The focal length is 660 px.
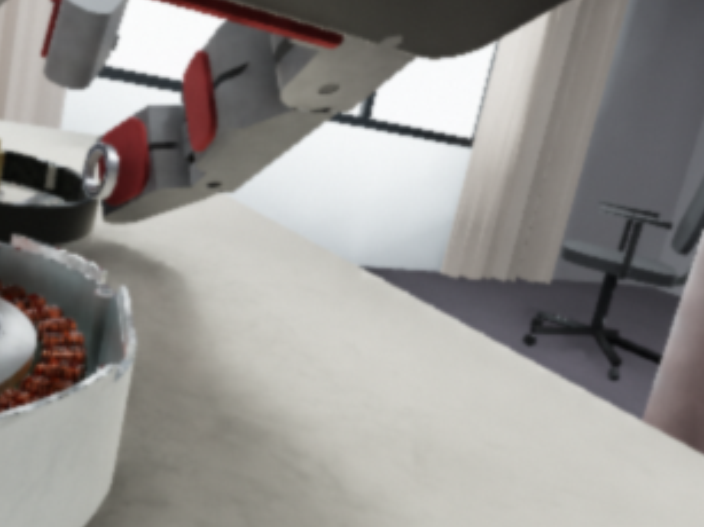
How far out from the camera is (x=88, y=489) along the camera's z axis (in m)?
0.093

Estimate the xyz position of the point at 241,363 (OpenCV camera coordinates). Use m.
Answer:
(-0.032, 0.027, 0.182)

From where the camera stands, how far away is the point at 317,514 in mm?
126

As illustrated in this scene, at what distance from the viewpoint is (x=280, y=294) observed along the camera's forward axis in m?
0.254

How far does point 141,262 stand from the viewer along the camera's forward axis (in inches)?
9.83

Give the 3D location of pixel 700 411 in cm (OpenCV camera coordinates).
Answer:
(19.4, 8.2, 42.2)

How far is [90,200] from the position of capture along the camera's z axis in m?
0.231

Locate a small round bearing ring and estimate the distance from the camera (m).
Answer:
[90,159], 0.236 m

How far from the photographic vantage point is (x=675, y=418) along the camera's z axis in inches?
17.26

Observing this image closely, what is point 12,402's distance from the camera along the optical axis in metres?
0.090

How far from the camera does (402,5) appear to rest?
138 millimetres
